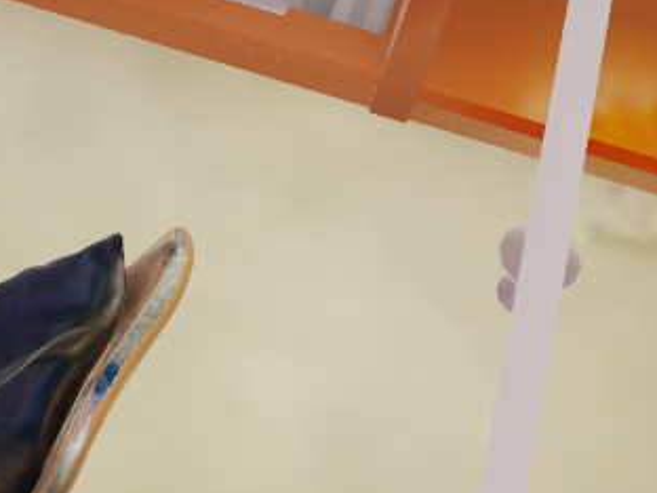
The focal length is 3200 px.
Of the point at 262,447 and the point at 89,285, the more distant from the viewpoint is the point at 262,447.
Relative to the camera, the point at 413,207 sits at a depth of 5.11 meters.
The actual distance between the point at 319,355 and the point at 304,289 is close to 0.12 meters.
